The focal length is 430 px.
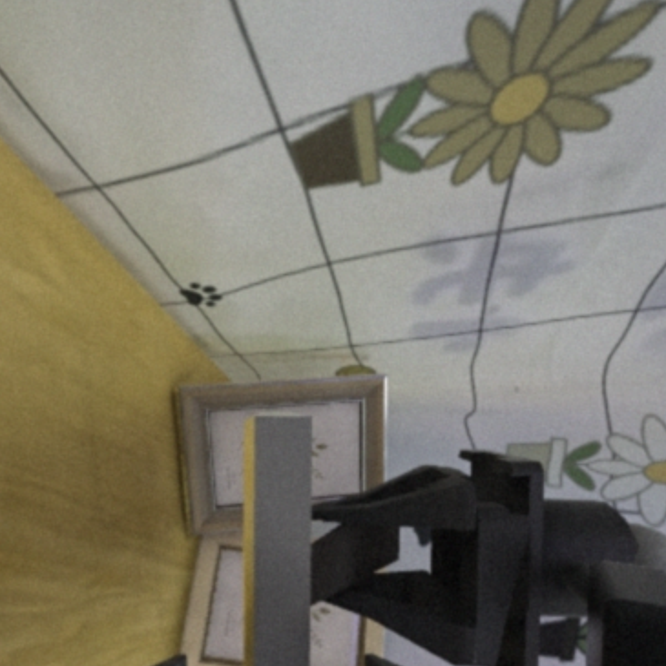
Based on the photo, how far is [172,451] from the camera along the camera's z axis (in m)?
0.35

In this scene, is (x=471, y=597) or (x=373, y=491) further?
(x=373, y=491)

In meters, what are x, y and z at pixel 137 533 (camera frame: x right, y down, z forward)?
(-0.155, 0.160, 0.294)

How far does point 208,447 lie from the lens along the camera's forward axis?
374 mm

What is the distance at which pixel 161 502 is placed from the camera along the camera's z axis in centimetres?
32.9

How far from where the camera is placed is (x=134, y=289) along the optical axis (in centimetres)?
32.9

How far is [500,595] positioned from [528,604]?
0.01 metres

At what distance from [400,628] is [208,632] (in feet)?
0.85

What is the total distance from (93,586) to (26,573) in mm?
60

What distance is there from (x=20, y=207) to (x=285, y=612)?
0.25 m

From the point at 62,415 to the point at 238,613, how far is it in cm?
25.8

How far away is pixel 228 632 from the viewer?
342mm

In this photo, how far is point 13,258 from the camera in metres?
0.23

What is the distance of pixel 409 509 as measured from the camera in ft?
0.62

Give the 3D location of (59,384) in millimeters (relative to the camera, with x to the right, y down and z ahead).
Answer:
(-170, 34, 242)

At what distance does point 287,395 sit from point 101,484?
7.13 inches

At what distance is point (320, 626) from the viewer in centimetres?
36.3

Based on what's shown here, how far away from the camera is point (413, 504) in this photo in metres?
0.19

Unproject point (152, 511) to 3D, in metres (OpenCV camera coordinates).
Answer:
(-0.152, 0.151, 0.315)
